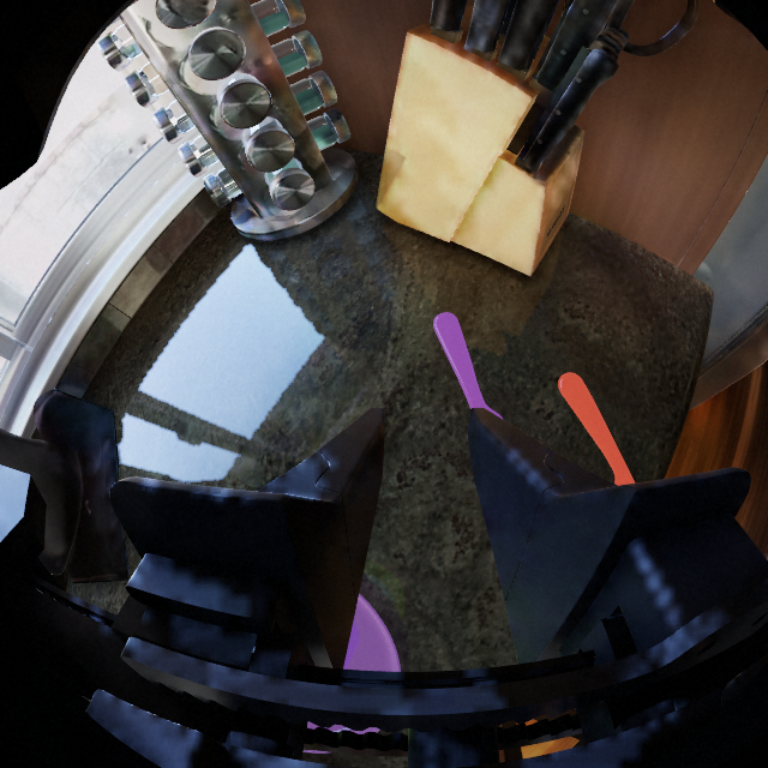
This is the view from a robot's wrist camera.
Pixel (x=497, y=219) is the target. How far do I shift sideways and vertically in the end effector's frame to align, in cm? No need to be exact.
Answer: right: 7, then up: 7
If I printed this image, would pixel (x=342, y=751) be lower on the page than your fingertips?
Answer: yes
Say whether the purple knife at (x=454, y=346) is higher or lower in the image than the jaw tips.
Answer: higher
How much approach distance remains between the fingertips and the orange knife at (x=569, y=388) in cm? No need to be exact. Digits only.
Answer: 15
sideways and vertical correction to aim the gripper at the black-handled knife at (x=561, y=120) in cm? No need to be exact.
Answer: right: 9, then up: 13
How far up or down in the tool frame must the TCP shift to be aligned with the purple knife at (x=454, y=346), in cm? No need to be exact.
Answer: down: 4
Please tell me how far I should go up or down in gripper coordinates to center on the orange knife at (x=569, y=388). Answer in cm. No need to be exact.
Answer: down: 6
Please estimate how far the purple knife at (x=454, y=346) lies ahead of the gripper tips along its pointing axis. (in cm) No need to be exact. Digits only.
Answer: 20
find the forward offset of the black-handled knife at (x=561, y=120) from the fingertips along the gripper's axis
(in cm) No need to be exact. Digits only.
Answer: 12
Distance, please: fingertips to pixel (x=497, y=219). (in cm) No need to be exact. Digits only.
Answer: 24
